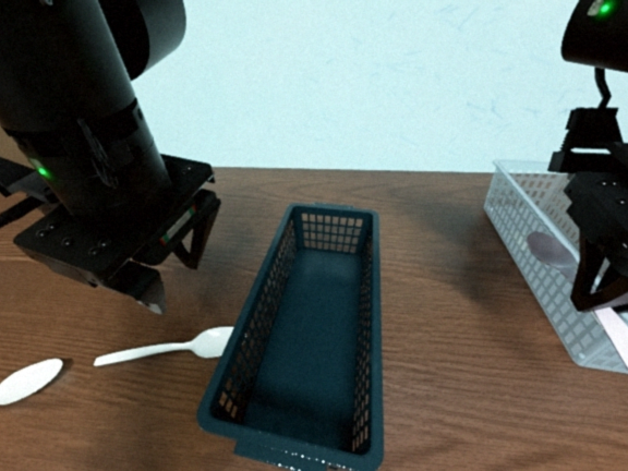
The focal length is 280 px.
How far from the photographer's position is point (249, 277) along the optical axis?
0.399 m

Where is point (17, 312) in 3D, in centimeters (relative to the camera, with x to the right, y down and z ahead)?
(-38.9, 10.1, 34.0)

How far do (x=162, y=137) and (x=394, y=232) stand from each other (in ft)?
1.878

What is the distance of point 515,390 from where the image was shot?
0.956ft

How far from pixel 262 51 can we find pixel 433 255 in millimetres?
488

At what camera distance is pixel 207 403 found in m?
0.198

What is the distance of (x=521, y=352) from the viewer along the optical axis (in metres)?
0.324

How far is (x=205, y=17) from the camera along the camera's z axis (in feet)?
1.662

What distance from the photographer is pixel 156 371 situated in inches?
11.41

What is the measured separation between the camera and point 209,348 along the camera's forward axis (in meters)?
0.310

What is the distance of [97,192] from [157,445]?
0.776 feet

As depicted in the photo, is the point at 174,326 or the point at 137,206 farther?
the point at 174,326

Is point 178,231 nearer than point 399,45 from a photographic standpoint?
Yes

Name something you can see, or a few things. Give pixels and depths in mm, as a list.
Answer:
- white plastic spoon (24, 377): 274 mm
- dark plastic container (306, 417): 262 mm

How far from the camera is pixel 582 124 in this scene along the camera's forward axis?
0.223m

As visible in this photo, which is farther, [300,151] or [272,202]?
[300,151]

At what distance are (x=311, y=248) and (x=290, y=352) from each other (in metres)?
0.174

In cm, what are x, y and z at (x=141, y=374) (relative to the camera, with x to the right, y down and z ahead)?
(-18.5, 14.8, 28.6)
